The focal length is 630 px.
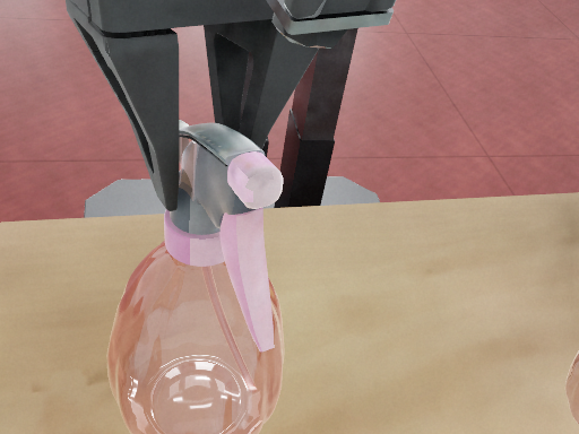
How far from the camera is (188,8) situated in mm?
180

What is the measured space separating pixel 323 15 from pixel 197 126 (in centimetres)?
10.6

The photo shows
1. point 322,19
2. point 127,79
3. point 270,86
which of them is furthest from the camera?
point 270,86

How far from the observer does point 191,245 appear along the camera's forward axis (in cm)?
24.3

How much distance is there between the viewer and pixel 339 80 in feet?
2.667

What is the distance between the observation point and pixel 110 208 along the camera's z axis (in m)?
1.220

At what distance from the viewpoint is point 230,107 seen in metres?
0.247

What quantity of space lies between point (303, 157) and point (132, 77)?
709 mm

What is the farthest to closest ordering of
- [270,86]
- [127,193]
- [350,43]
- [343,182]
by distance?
[343,182], [127,193], [350,43], [270,86]

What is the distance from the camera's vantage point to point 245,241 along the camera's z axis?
207mm

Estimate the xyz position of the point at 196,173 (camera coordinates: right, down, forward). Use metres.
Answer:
(-0.033, -0.016, 0.225)

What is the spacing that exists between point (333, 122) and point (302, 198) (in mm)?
138

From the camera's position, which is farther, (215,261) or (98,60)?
(215,261)

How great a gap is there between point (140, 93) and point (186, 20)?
2.6 centimetres

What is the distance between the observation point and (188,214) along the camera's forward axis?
23.8 centimetres

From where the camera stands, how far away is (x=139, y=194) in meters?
1.259

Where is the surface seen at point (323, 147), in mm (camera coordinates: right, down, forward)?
(48, -98, 882)

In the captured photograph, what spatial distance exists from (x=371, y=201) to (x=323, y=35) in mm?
1216

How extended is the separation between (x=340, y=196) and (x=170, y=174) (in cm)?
113.1

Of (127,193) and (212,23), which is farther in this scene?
(127,193)

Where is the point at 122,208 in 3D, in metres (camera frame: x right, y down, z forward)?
(-0.325, -0.017, 1.224)

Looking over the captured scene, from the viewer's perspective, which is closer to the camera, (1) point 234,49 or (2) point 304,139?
(1) point 234,49

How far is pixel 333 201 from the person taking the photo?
4.346 feet
